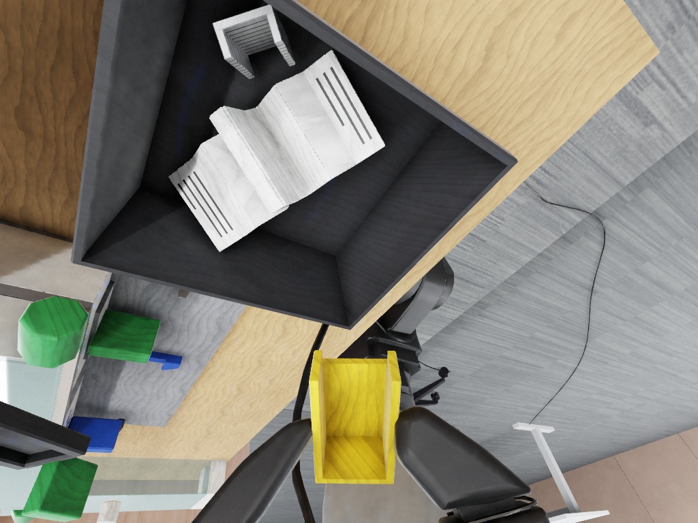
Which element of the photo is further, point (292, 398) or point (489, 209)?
point (292, 398)

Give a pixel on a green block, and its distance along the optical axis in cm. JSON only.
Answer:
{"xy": [121, 330], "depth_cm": 24.5}

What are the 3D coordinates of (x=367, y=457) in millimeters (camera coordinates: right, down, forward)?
(7, 79, 137)

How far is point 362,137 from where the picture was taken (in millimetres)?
161

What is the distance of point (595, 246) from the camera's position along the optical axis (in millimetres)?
1532

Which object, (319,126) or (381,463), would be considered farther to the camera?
(319,126)

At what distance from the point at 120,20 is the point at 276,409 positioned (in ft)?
1.407

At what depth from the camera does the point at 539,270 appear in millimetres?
1604

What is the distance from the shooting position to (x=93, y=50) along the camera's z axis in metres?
0.149

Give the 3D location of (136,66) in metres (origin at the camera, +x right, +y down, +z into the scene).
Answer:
(-0.075, -0.069, 0.120)

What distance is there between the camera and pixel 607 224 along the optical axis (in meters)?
1.440

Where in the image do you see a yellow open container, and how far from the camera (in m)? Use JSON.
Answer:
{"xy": [341, 431], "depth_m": 0.145}

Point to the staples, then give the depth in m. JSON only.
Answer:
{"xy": [255, 26], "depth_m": 0.125}

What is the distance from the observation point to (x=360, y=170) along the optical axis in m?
0.200

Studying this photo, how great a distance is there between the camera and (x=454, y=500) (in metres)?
0.103

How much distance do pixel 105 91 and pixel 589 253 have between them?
187.4 centimetres

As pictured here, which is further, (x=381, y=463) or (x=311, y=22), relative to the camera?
(x=381, y=463)

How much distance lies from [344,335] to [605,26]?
28.5cm

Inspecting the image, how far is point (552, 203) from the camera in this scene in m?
1.298

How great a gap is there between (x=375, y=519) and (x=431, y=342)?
1.699m
